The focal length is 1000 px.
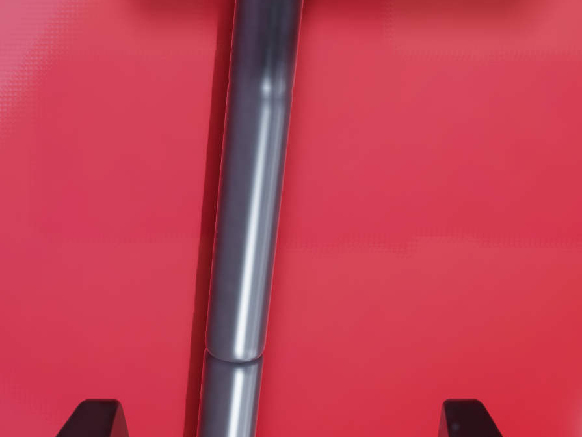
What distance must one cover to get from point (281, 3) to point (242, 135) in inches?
0.90

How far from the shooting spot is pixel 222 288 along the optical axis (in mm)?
177

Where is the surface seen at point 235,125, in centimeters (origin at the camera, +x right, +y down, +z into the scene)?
(-0.9, -1.6, 16.7)

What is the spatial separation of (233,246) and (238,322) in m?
0.01

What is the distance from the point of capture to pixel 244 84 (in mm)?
164

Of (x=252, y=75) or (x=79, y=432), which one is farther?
(x=252, y=75)

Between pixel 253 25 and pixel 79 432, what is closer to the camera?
pixel 79 432

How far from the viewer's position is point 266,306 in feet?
0.59

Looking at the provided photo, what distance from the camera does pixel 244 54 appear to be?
0.535 feet

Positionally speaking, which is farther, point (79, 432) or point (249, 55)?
point (249, 55)

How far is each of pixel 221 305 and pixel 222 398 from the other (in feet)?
0.06

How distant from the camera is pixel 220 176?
0.571 ft

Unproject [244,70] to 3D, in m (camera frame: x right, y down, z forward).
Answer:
(-0.008, -0.024, 0.164)

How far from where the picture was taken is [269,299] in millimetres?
182

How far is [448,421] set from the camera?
4.04 inches

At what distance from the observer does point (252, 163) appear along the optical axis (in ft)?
0.55

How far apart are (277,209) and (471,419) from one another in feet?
0.26
